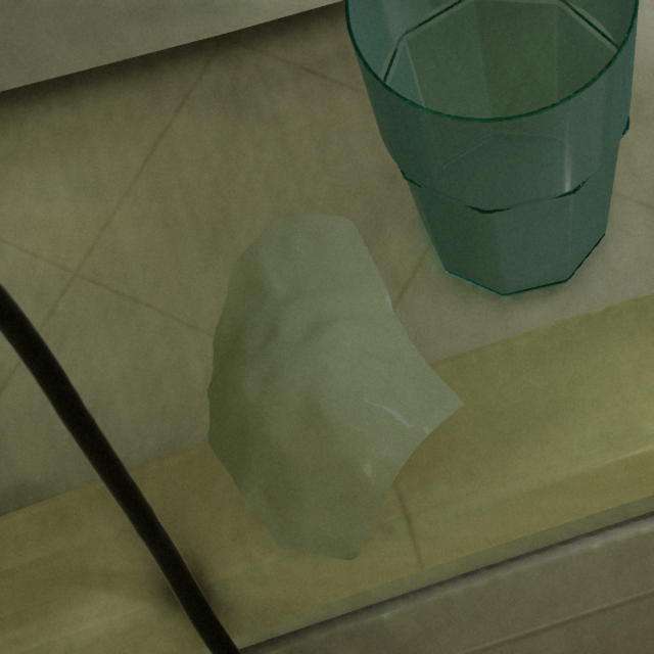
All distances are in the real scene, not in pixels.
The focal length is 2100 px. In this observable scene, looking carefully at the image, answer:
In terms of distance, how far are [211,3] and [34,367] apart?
0.214 meters

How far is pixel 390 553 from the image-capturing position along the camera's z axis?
708 millimetres

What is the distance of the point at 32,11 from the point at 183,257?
101mm

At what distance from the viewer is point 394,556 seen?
71.2cm

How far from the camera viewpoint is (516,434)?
69.6cm

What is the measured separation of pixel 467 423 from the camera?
704mm

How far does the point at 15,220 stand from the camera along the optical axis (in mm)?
767

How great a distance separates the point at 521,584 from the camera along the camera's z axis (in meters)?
0.791

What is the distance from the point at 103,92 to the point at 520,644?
282mm

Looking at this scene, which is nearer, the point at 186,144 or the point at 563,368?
the point at 563,368

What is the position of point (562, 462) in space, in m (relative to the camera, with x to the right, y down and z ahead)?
(0.078, 0.045, 0.691)

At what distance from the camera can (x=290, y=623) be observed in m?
0.767

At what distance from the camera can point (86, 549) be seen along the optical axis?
2.312ft

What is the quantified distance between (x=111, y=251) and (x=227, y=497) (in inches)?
4.24

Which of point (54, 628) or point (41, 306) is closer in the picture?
point (54, 628)

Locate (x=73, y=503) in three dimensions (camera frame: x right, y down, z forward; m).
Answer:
(-0.087, 0.060, 0.716)

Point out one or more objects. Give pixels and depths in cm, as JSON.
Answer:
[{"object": "black cord", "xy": [126, 489], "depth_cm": 62.9}]
